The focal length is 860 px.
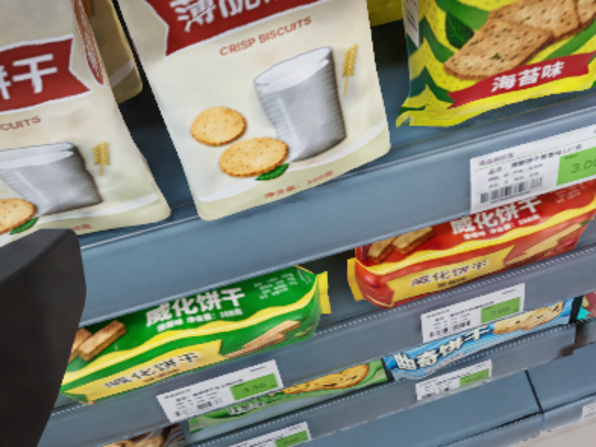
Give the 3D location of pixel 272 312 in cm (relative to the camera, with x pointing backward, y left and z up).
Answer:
(-56.3, 1.6, -5.7)

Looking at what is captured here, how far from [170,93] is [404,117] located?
0.415 feet

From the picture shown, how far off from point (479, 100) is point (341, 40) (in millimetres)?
83

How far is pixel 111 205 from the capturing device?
35.7 cm

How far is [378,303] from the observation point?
0.606 metres

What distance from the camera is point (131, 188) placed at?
0.352m

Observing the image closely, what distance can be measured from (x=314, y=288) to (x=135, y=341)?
4.57 inches

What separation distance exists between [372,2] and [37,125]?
17.0cm

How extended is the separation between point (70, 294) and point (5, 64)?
0.659 ft

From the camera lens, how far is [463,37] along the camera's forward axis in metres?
0.322

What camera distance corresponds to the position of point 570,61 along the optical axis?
1.157 ft

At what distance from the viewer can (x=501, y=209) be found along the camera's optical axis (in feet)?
1.897

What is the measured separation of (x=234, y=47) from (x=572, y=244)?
0.396 meters

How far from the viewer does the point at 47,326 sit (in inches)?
4.02

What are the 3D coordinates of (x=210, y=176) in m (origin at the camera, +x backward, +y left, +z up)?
(-0.341, 0.034, 0.018)

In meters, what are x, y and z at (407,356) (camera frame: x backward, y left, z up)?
(-0.803, -0.102, -0.124)

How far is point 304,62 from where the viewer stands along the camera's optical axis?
0.309 meters

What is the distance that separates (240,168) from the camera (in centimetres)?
33.9

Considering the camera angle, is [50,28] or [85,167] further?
[85,167]
